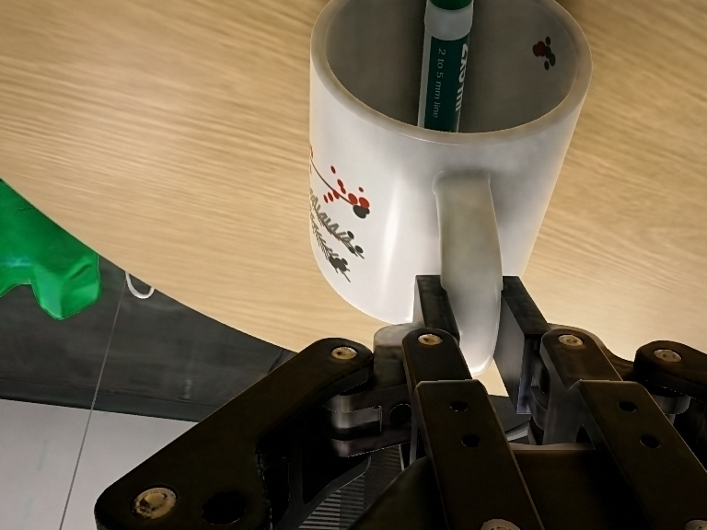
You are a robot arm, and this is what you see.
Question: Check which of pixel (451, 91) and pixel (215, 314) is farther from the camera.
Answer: Pixel (215, 314).

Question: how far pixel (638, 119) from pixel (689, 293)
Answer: 8.0 in.

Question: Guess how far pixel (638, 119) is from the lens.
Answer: 10.6 in.

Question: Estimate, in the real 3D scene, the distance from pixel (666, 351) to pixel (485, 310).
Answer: 1.8 in.

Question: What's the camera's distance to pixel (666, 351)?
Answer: 4.6 in.

